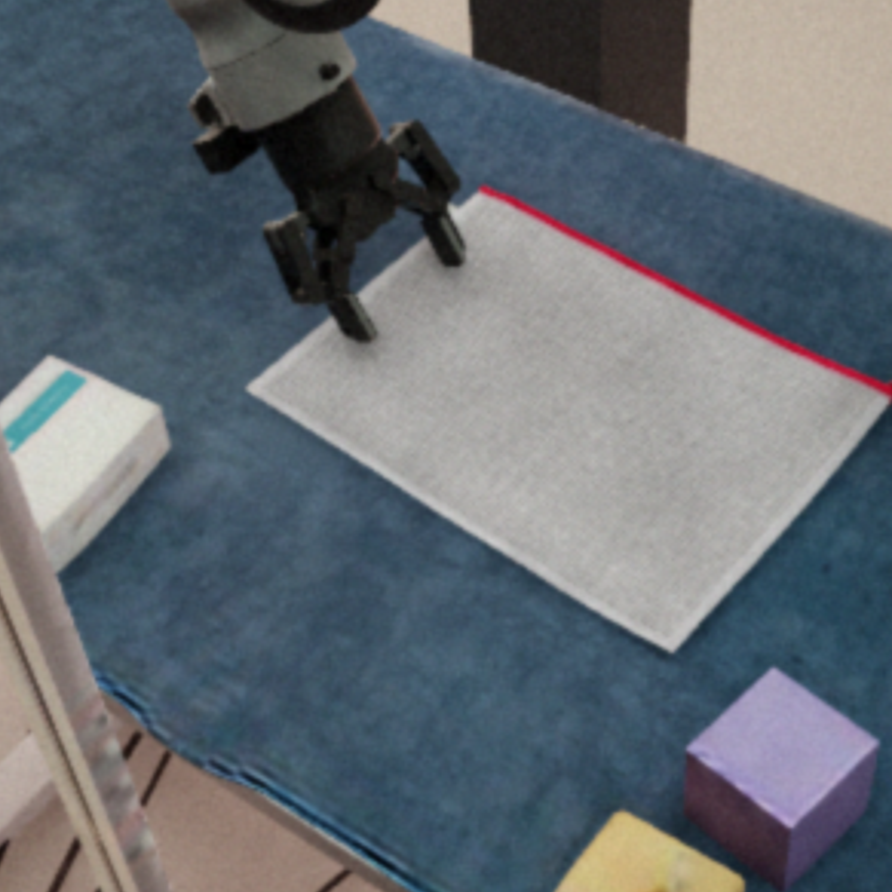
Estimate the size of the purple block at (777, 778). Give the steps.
True span ≈ 9.7 cm
Edge pixels: (723, 847), (833, 708)
Apparent span = sqrt((833 - 723)^2 + (847 - 708)^2) = 177 px
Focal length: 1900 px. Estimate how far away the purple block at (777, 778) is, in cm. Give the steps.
Depth = focal length * true span / apparent span = 1900 * 9.7 / 177 = 104.1 cm
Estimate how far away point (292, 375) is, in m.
1.285
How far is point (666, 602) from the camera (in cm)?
113.1
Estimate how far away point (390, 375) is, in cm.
127.7
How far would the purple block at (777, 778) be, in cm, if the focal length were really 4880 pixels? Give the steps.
Depth = focal length * true span / apparent span = 4880 * 9.7 / 177 = 267.4 cm
